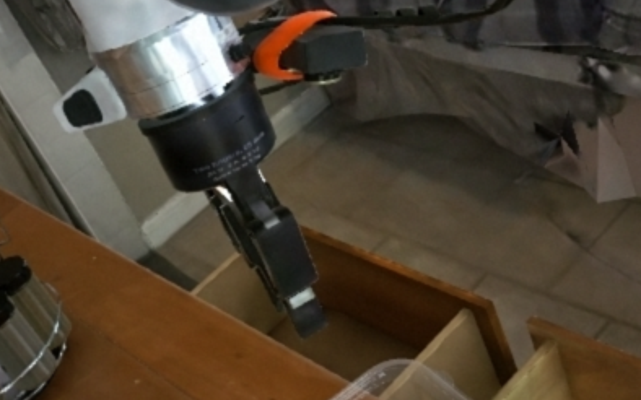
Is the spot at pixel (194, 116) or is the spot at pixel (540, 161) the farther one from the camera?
The spot at pixel (540, 161), by depth.
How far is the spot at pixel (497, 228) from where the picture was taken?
It's 2.23 metres away.
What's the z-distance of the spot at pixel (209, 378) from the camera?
Around 0.84 metres.
